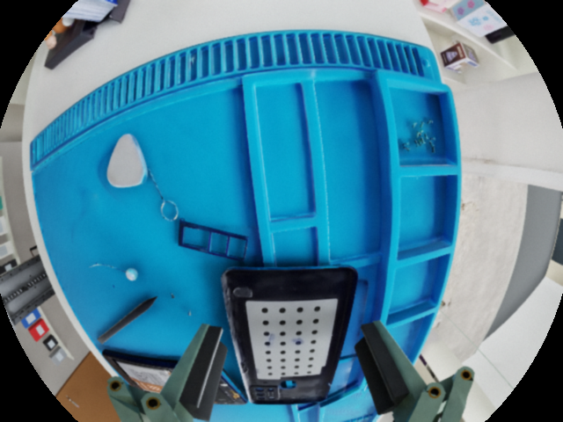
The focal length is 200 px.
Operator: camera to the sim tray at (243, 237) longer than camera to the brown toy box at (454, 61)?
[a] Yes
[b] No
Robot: b
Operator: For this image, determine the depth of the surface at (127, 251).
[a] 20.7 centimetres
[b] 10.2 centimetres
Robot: b
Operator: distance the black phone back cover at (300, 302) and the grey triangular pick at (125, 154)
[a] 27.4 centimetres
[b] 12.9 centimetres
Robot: b
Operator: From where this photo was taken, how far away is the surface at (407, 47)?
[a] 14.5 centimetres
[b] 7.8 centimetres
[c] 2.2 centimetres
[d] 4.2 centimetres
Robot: b
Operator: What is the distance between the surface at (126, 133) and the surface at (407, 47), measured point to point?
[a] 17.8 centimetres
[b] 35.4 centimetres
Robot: a
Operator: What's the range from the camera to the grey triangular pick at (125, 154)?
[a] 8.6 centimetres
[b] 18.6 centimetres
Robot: a
